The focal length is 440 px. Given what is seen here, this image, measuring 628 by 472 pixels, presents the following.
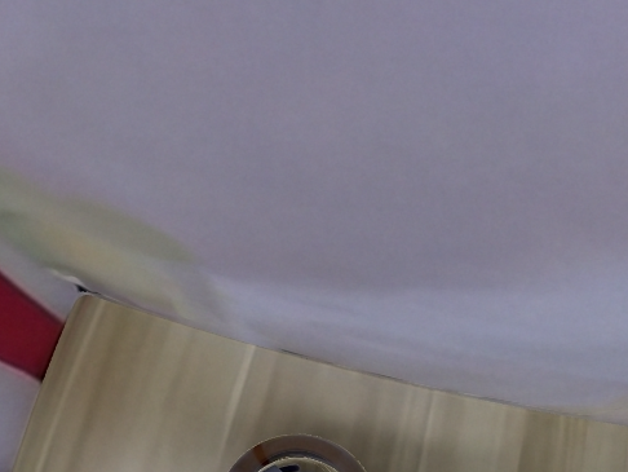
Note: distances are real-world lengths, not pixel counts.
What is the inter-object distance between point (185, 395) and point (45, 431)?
0.397 ft

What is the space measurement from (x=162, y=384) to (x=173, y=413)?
0.078 ft

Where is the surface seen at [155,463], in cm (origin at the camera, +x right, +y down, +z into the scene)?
(-11.3, 16.1, 27.3)

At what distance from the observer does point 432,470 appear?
0.918 feet

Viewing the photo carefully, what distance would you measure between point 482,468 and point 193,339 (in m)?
0.241

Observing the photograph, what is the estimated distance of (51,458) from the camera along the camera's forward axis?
0.874 feet

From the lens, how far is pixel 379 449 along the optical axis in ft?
0.943

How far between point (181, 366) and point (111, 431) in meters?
0.074

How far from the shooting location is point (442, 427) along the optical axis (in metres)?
0.296

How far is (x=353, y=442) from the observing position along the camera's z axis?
0.289m

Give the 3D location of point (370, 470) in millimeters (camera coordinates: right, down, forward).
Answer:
(41, 163, 279)

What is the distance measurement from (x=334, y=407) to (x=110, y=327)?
18.7 centimetres

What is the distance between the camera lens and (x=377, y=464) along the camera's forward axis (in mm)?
281

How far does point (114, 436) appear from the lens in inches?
11.06

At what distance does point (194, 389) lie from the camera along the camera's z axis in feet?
0.997

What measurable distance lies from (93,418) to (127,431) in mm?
30

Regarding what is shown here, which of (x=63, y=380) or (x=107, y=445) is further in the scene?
(x=63, y=380)

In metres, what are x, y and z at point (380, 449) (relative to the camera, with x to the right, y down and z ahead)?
(0.049, 0.150, 0.287)

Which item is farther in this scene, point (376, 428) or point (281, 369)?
point (281, 369)

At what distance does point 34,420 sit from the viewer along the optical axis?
0.280 m
